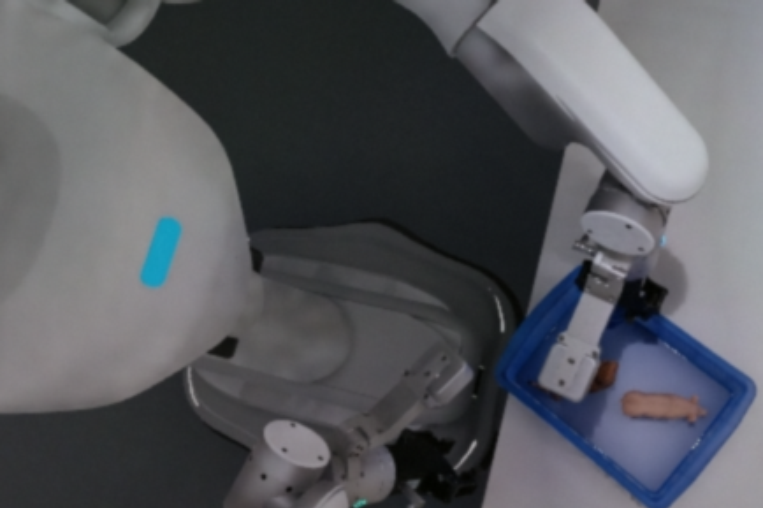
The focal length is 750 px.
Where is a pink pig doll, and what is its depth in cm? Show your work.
Pixel: (632, 398)
Opposite edges: (620, 402), (706, 409)
Size in pixels = √((706 - 620)² + (409 - 402)²) = 86 px
True size ≈ 9.9 cm
Distance from the camera = focal length × true size / size in pixels = 750 × 9.9 / 86 = 86.3 cm
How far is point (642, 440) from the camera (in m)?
0.892
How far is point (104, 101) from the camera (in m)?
0.629
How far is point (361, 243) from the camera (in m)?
1.737
